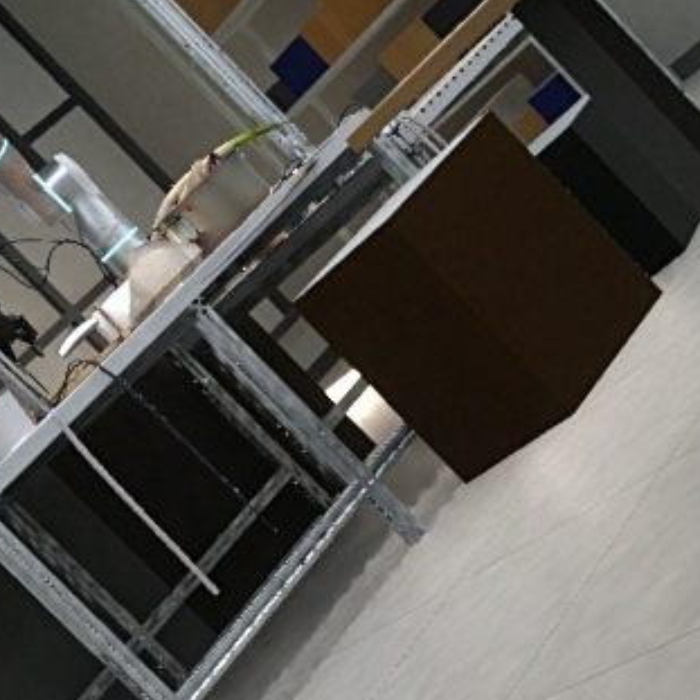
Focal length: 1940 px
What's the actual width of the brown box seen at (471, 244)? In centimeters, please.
60 cm
